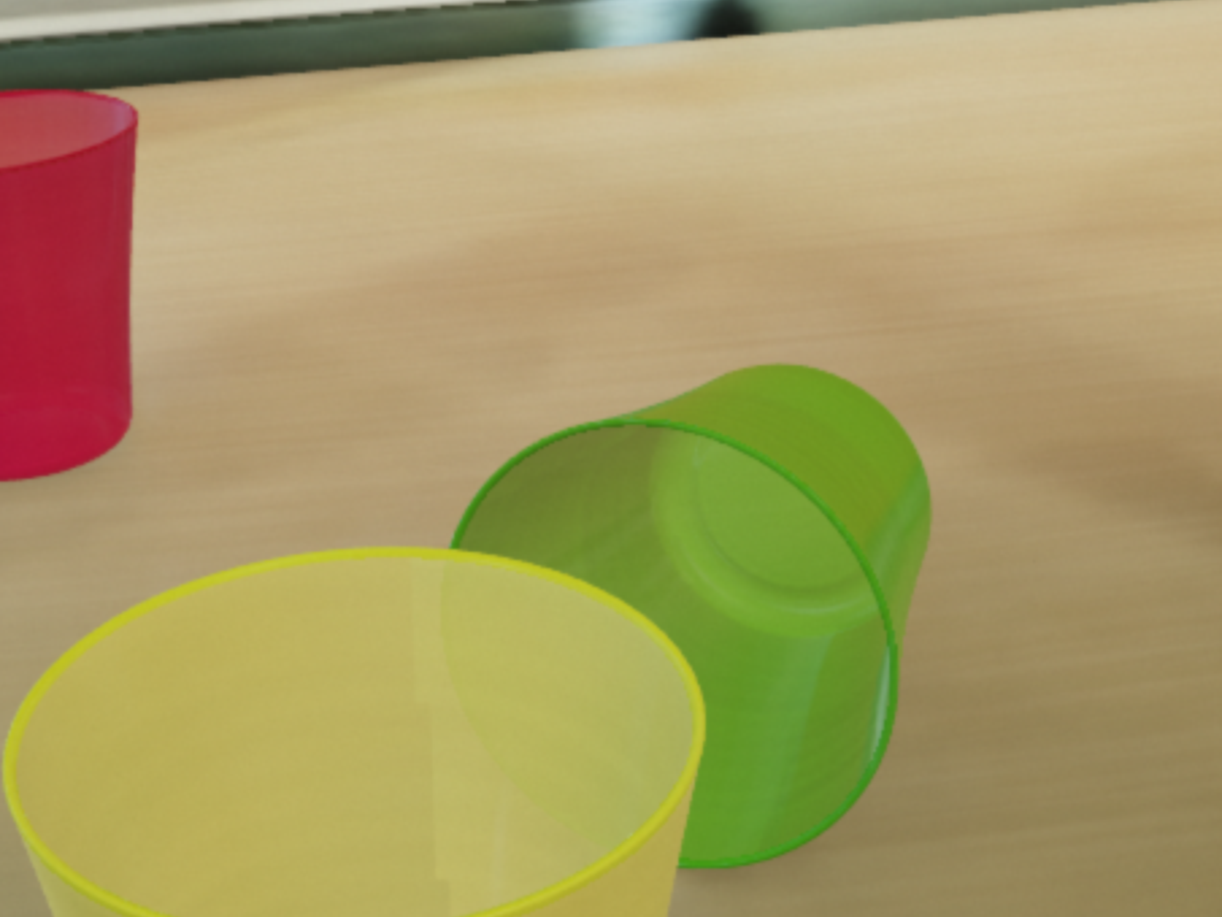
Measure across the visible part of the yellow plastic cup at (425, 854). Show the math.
Actual span ≈ 6.5 cm
Edges: (30, 854), (678, 854)
Apparent span = 678 − 30 = 648 px
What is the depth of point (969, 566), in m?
0.39
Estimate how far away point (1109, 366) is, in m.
0.49
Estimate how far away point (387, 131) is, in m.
0.74
